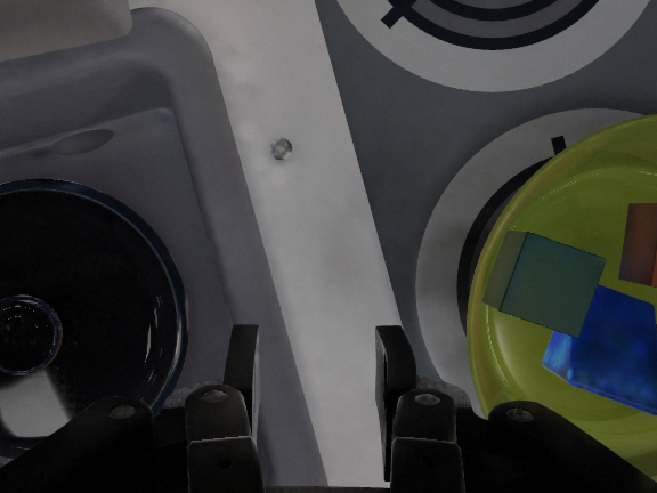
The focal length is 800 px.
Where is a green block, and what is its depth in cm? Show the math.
Location: (537, 280)
Edge pixels: (495, 264), (593, 298)
Apparent size = sqrt((593 - 495)^2 + (298 - 264)^2) = 104 px
True size ≈ 3.3 cm
Depth = focal length * true size / apparent size = 800 * 3.3 / 104 = 25.4 cm
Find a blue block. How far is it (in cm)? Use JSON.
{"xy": [616, 339], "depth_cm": 24.4}
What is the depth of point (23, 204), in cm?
32.2
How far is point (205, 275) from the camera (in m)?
0.338
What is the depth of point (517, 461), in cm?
15.2
